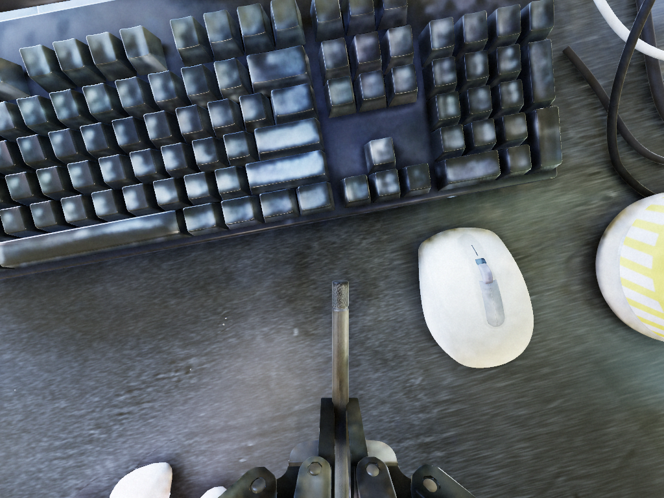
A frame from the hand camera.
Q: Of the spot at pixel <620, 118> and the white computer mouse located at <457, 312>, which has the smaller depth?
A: white computer mouse located at <457, 312>
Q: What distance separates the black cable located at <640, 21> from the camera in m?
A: 0.127
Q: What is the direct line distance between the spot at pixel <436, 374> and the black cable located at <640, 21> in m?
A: 0.248
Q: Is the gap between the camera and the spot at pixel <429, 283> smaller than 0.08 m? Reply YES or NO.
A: NO
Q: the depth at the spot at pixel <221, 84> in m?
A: 0.128
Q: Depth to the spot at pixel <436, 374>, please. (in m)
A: 0.166
